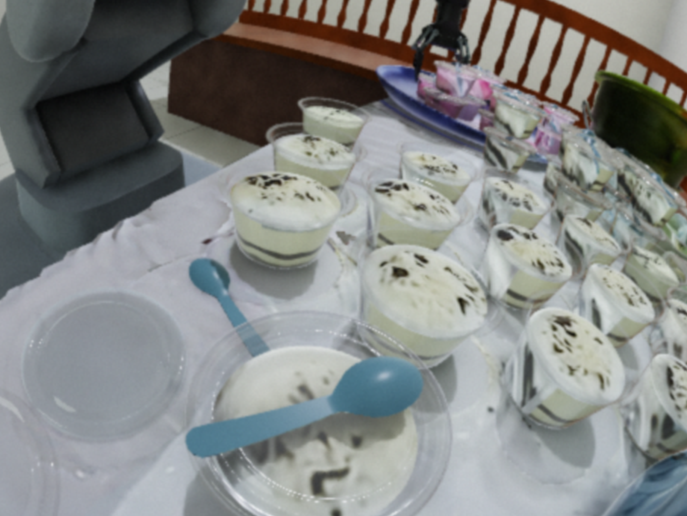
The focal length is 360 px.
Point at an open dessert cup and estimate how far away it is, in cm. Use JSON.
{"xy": [265, 197], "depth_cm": 19.3}
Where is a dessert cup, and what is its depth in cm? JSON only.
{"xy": [513, 112], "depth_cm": 41.5}
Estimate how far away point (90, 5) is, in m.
0.21
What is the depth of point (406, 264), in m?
0.17
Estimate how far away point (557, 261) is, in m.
0.22
